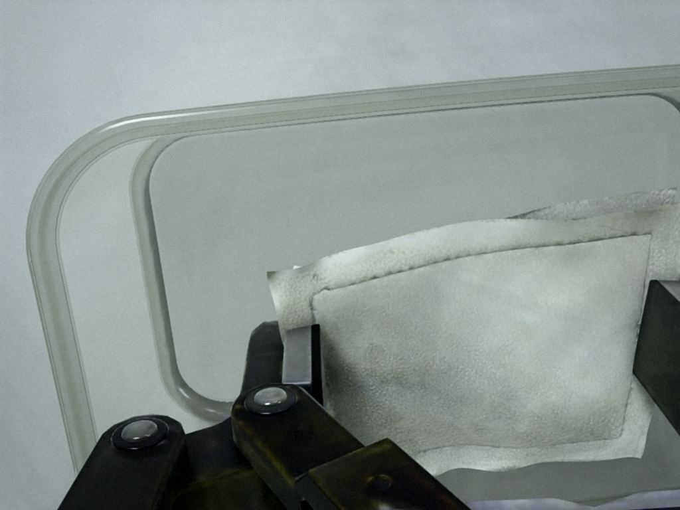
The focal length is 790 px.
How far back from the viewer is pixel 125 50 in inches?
7.84

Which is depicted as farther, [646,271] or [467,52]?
[467,52]

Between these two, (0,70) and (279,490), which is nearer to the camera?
(279,490)

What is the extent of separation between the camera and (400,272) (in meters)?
0.142

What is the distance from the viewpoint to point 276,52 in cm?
20.2

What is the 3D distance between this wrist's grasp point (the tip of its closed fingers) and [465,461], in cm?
3.3

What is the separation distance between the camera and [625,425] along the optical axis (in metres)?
0.171

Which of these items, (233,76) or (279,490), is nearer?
(279,490)

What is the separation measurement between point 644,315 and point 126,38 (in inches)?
5.42

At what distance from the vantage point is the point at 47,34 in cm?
19.6

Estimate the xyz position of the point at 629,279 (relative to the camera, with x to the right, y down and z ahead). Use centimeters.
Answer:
(5.5, 0.5, 15.2)

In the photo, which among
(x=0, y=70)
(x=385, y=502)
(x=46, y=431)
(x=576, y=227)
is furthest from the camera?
(x=46, y=431)

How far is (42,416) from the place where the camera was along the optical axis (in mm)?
231

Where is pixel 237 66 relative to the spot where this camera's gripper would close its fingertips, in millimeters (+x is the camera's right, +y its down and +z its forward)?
(-54, -61, 34)

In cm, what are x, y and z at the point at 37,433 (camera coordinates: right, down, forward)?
(-8.8, 5.2, 23.2)

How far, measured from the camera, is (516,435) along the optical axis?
166 millimetres

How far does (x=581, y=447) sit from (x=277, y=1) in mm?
128

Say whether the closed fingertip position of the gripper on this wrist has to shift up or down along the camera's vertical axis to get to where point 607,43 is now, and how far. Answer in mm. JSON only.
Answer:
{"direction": "up", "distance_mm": 68}

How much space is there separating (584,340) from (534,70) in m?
0.084

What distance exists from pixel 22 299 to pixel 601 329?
15.2cm

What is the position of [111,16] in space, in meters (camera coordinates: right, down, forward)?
(-0.057, -0.059, 0.196)

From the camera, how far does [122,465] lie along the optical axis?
10.4 cm

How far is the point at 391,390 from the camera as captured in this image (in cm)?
15.6

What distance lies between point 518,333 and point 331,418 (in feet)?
0.183

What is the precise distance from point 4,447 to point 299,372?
14.5cm

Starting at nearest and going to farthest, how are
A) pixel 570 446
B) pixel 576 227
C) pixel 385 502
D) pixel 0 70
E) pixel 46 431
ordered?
pixel 385 502 → pixel 576 227 → pixel 570 446 → pixel 0 70 → pixel 46 431

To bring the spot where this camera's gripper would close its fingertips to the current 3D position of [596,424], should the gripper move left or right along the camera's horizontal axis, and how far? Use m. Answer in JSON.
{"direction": "right", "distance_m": 0.026}
